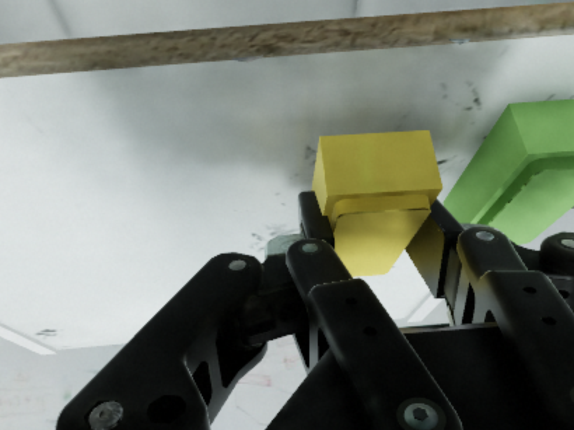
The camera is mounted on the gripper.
The image puts the green block located at (511, 172) at a depth of 15 cm.
In this photo, of the point at (9, 139) and the point at (154, 25), the one closer to the camera is the point at (9, 139).
The estimated distance from the green block located at (511, 172) to the point at (154, 25) is 41 cm.
The distance from the camera to the point at (130, 130) comes out to 15 cm.
